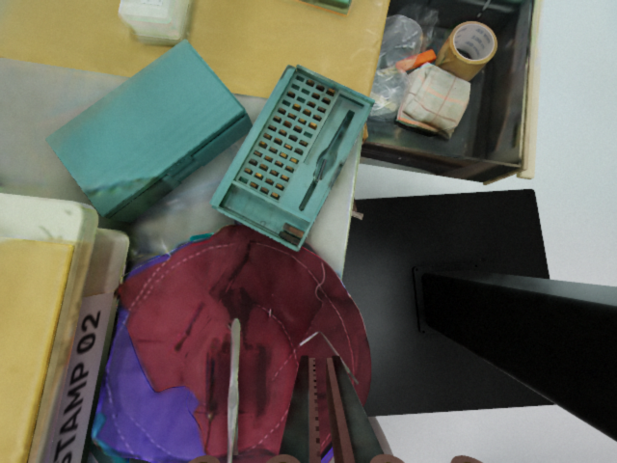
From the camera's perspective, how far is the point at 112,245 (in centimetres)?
13.7

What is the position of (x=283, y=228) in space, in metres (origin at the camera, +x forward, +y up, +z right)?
(0.144, 0.002, -0.017)

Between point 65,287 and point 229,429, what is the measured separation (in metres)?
0.119

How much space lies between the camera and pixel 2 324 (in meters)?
0.094

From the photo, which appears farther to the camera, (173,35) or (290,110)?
(173,35)

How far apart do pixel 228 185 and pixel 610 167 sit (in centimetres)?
163.2

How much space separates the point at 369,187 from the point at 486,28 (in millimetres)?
566

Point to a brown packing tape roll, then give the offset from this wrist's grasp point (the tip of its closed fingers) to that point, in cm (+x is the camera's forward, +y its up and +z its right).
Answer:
(457,66), offset (31.1, 40.1, 28.8)

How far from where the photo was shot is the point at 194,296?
14.3 cm

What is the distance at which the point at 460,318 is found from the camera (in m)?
0.422

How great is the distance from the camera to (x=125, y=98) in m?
0.145

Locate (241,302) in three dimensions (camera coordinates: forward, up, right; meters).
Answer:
(0.144, -0.048, -0.046)

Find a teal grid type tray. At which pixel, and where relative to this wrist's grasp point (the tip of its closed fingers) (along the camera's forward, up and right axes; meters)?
[308,194], offset (0.047, 0.101, -0.006)

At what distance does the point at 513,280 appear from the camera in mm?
383

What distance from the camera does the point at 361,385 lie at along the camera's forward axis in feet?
0.467

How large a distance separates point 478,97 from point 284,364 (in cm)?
61.3

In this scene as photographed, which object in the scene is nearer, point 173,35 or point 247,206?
point 247,206

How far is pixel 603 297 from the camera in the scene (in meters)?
0.245

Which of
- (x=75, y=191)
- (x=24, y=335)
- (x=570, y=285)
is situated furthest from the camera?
(x=570, y=285)
